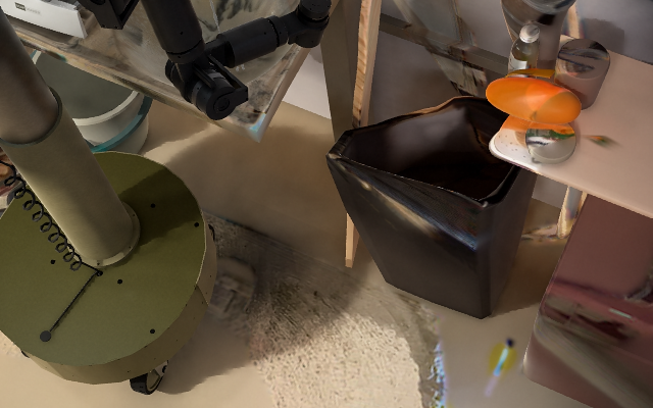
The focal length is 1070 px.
Please tell me the depth of the black bin at (466, 248) as seen from the camera.
Options: 1.73 m | 2.44 m
2.44 m

Could you estimate how far the orange ellipsoid at (554, 106) is from the camera?
Options: 3.44 m | 2.07 m | 1.25 m
2.07 m

Depth to point (166, 216), please.
Options: 1.58 m | 2.73 m
2.73 m

which is nearer, the small bottle at (522, 44) or point (52, 208)
Options: the small bottle at (522, 44) | point (52, 208)
the small bottle at (522, 44)

